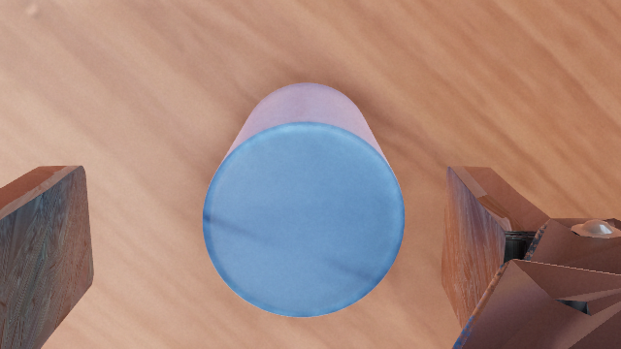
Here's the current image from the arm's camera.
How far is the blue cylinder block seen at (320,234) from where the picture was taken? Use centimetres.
The distance from the camera to the blue cylinder block seen at (320,234) is 10.0 centimetres.
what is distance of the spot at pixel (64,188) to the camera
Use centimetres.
From the lens, the spot at pixel (64,188) is about 10.4 centimetres away.
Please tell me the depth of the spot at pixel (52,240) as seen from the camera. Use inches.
In this image, the depth of the spot at pixel (52,240) is roughly 3.9 inches.
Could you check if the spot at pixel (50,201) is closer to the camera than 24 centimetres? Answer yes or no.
yes
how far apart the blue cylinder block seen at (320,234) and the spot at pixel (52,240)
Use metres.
Taking depth into account, the blue cylinder block seen at (320,234) and the spot at pixel (52,240) are 0.038 metres apart.
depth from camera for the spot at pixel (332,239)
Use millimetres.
The z-distance from the camera to the spot at pixel (332,239) is 100 millimetres.
